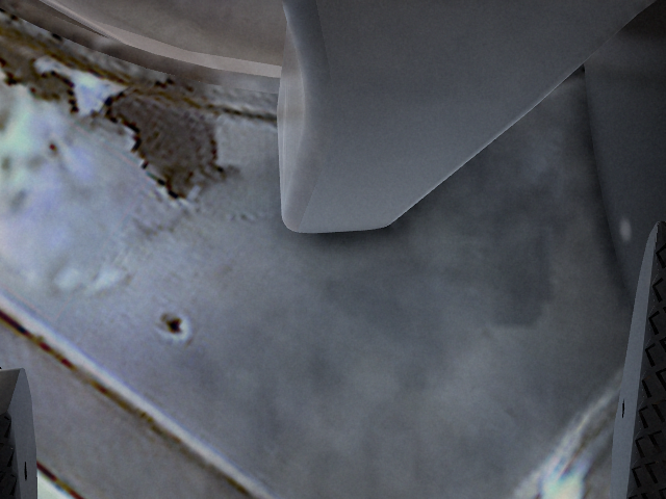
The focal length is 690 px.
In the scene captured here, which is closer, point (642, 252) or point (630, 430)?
point (630, 430)

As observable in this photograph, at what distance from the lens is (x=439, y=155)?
0.289 ft

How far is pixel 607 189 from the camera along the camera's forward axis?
13.3 cm

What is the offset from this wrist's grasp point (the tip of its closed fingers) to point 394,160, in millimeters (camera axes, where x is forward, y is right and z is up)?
(2, 9, 32)

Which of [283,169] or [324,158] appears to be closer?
[324,158]

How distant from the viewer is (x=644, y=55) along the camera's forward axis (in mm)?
107

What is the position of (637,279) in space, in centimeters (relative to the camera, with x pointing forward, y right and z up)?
(12.6, 5.5, -0.5)

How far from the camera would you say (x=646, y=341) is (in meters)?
0.063

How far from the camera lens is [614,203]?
0.426ft

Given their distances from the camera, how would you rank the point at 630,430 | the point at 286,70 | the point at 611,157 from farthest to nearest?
1. the point at 611,157
2. the point at 286,70
3. the point at 630,430

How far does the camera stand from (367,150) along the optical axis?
0.275 feet

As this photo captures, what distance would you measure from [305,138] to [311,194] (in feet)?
0.076

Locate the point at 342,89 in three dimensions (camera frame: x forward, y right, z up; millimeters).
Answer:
(64, 1, 15)

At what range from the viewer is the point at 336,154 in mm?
85

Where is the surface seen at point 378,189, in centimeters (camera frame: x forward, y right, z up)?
(10.5, 0.7, 0.9)

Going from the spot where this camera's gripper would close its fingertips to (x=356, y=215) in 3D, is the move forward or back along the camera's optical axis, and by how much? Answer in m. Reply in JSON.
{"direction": "forward", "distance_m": 0.038}

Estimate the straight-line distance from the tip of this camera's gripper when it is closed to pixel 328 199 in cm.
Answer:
3.6

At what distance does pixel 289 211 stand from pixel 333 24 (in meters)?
0.073

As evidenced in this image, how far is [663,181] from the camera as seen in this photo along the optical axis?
10.6 cm

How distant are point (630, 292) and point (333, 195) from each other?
6.3cm

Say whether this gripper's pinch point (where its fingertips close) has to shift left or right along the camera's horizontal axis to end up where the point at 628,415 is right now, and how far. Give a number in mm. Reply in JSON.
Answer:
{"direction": "right", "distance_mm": 31}

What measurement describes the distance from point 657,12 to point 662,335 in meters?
0.062

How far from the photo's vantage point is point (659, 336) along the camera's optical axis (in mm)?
61

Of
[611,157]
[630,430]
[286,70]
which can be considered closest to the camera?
[630,430]
